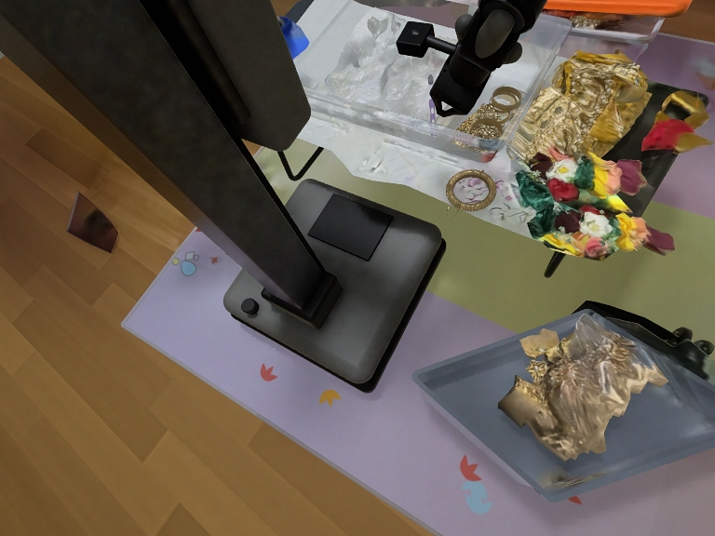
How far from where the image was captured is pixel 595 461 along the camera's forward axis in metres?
0.77

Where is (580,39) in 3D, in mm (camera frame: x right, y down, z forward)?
(593, -608, 1034)

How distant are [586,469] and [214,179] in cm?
86.4

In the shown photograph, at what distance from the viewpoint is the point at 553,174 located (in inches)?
28.77

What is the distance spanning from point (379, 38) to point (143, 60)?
2.541ft

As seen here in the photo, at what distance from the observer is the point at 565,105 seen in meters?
0.71

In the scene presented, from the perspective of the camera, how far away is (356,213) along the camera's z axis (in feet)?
3.58

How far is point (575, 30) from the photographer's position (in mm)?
1010

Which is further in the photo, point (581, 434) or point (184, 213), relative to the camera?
point (581, 434)

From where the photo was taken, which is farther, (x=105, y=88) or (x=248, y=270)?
(x=248, y=270)

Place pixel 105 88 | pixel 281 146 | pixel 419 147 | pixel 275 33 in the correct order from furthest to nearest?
pixel 419 147 → pixel 281 146 → pixel 275 33 → pixel 105 88

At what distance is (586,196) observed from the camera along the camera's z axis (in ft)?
2.46

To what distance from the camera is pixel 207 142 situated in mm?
477

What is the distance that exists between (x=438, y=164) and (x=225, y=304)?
66.8cm

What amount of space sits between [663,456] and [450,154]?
2.274ft

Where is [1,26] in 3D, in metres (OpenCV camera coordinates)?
(-0.274, -0.186, 0.299)

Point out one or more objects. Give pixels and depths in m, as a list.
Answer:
- dark reddish-brown slab (86, 217): 1.500 m
- gold bangle (450, 195): 0.803 m

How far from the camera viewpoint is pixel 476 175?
81.5cm
